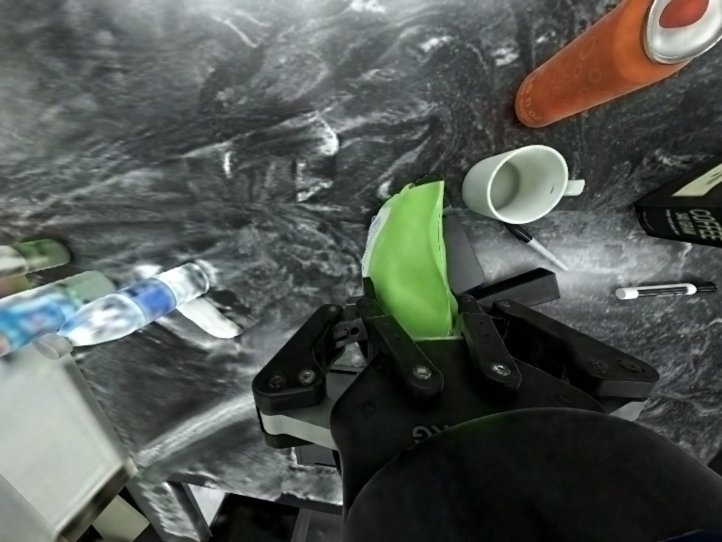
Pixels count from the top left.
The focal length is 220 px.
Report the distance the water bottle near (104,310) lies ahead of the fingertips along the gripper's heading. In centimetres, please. The water bottle near (104,310): 11.9 cm.
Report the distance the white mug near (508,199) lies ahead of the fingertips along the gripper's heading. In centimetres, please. The white mug near (508,199): 18.4 cm.
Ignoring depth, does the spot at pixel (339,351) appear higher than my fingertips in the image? No.
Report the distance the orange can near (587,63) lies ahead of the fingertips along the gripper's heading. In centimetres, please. The orange can near (587,63): 7.4 cm.
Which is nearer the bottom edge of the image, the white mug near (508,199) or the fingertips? The fingertips are closer to the bottom edge than the white mug near (508,199).
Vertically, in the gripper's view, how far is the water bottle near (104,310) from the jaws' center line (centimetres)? Roughly 8.8 cm down.
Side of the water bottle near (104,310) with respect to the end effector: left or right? Left, judging by the image.
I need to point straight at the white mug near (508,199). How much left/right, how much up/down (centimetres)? Move the gripper 19.4 cm right and 5.6 cm up.
